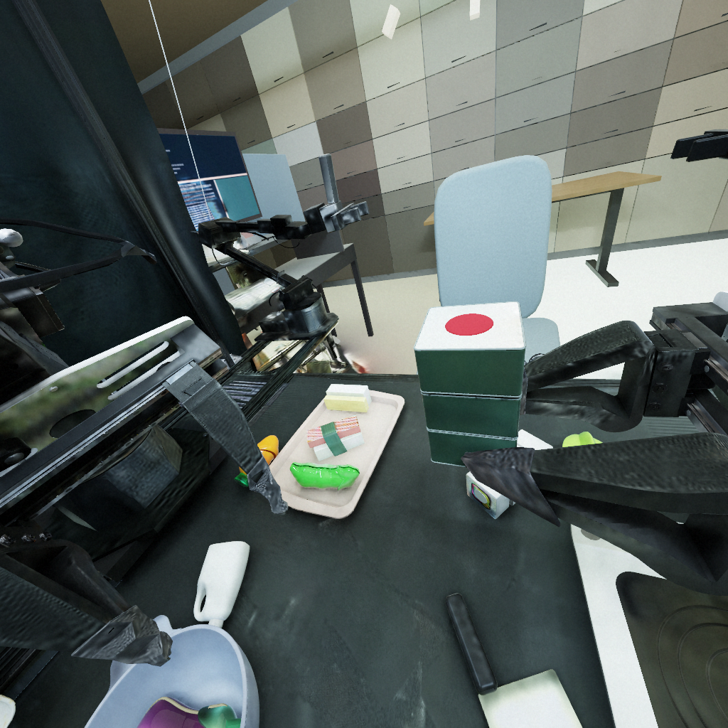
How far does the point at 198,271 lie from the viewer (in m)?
0.748

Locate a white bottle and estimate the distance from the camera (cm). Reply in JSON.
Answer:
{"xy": [232, 554], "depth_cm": 29.3}

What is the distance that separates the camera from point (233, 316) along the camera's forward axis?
0.812 m

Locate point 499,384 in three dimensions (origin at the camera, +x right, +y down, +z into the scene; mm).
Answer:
(50, 7, 104)

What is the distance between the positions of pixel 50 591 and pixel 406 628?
0.796 feet

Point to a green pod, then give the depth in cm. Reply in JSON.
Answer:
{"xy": [326, 478], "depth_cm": 35.1}

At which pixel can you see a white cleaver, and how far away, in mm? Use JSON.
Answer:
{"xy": [531, 701], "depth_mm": 190}

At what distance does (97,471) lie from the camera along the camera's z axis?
0.321m

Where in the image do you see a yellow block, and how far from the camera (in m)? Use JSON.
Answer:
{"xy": [346, 406], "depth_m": 0.474}

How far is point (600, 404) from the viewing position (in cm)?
14.6

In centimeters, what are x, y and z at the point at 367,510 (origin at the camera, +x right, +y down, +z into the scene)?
(0.5, 17.1, 33.2)

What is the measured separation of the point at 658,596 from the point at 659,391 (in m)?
0.177

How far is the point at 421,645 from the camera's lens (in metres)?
0.227

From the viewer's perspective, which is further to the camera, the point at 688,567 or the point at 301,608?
the point at 301,608

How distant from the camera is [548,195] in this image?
0.822m

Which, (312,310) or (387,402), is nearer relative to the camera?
(387,402)

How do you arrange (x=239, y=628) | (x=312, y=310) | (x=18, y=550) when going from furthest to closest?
(x=312, y=310)
(x=239, y=628)
(x=18, y=550)

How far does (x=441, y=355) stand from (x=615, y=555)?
0.831 feet

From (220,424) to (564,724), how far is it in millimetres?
284

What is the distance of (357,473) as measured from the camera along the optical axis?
13.67 inches

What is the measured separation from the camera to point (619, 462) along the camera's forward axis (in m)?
0.090
